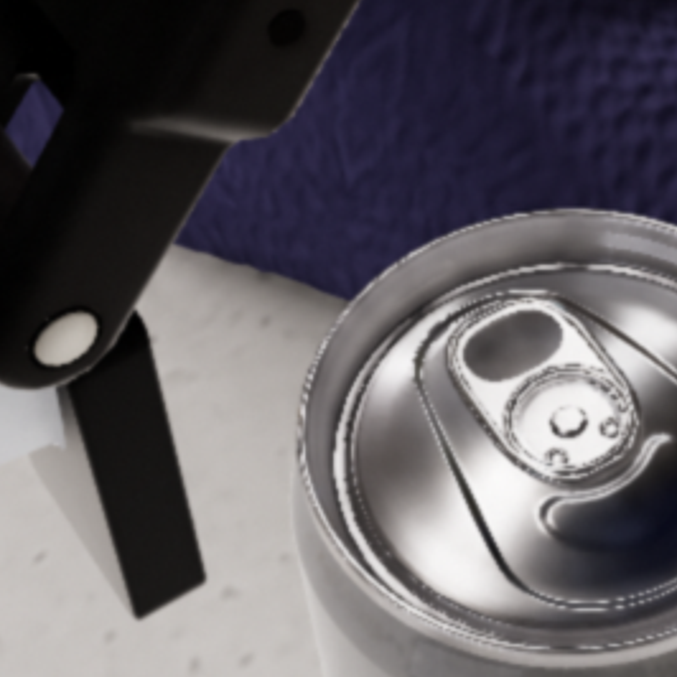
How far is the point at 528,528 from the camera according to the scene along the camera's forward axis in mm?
228

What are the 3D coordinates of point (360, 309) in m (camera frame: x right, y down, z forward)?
(0.002, -0.003, 0.243)

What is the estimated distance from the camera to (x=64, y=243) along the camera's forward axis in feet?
0.54

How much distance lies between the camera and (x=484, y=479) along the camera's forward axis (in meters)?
0.23

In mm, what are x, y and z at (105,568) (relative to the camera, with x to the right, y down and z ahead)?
(-20, 20, 205)

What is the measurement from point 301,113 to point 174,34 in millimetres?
196

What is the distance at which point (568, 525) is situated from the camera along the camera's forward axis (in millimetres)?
227

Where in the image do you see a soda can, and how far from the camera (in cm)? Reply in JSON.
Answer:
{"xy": [472, 426], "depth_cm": 23.5}

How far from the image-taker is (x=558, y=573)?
0.739ft

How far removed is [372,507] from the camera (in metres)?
0.23

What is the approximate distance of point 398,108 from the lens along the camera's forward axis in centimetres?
33.8

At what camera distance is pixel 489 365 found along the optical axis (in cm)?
24.0
